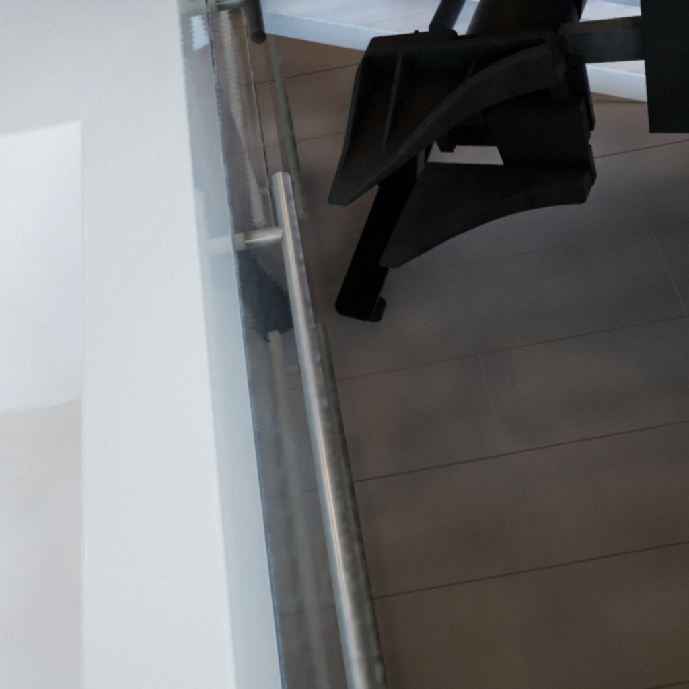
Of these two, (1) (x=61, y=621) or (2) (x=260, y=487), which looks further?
(1) (x=61, y=621)

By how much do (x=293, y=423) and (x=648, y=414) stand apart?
0.871 m

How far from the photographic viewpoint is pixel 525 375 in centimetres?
111.3

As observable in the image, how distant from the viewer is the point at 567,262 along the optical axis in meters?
1.192

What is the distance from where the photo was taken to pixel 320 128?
4.482ft

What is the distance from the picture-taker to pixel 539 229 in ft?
4.015

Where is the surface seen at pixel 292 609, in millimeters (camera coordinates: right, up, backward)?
(-26, -131, -292)

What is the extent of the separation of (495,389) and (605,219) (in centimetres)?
44.4

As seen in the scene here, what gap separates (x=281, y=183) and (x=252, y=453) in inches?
7.26

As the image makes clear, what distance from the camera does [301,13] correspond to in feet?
1.694

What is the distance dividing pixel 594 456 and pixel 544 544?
0.597ft

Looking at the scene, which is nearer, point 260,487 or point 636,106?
point 260,487

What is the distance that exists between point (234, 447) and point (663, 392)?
1050 mm

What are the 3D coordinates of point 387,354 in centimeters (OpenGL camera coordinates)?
(8.5, -2.0, -115.0)

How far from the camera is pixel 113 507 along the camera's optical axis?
206mm

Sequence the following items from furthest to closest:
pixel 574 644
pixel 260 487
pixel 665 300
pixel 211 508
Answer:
pixel 665 300 > pixel 574 644 > pixel 260 487 > pixel 211 508

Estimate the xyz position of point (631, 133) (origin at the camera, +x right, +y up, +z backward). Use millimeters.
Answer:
(629, 462, -1292)

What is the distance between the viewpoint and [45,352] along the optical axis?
336 mm

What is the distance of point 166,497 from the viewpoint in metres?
0.206

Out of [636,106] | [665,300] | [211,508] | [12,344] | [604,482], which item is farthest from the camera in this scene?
[636,106]

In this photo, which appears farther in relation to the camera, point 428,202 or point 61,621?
point 428,202

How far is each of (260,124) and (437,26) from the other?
0.274 meters

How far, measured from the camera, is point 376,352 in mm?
1153
